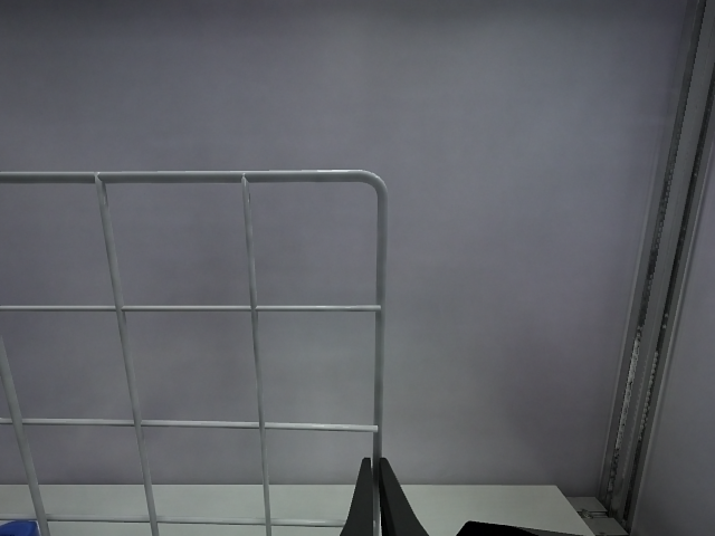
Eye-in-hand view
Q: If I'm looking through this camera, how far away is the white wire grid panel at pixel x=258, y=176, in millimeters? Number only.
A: 82
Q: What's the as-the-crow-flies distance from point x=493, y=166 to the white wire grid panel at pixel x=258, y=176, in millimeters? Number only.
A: 347
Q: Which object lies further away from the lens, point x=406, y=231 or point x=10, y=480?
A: point x=10, y=480
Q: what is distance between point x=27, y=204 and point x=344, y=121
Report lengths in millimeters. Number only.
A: 459
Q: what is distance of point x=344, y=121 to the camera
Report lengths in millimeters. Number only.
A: 319
